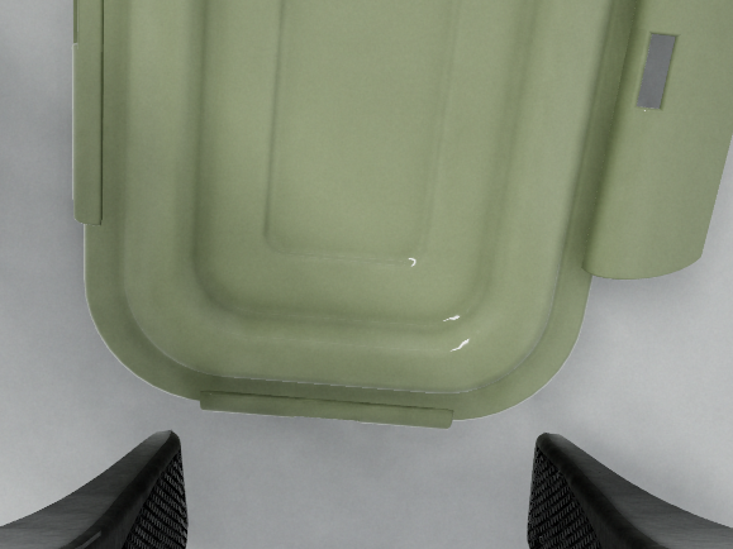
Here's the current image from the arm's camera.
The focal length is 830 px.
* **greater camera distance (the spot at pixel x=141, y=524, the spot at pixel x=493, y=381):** spot at pixel x=493, y=381
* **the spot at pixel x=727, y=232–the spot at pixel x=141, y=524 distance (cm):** 16.3
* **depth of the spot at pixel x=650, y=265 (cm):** 16.2
